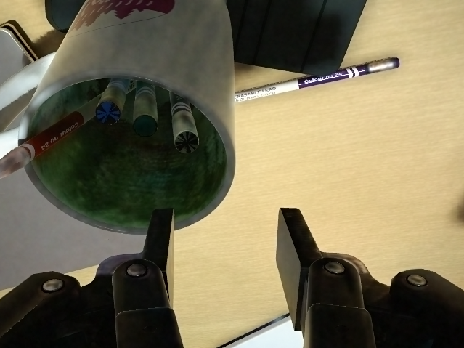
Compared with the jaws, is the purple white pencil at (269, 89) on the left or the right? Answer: right
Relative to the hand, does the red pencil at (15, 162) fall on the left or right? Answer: left
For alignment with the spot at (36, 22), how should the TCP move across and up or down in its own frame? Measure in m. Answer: 0.117 meters to the left, then 0.053 meters up
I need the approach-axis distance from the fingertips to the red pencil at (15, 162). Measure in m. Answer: approximately 0.020 meters
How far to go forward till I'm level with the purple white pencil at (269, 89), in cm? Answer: approximately 20.3 centimeters
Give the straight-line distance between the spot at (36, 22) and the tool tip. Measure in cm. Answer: approximately 23.8 centimeters
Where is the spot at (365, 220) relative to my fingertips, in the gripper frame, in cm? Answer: 13.6 centimeters to the right, then 11.8 centimeters down, then 25.8 centimeters forward
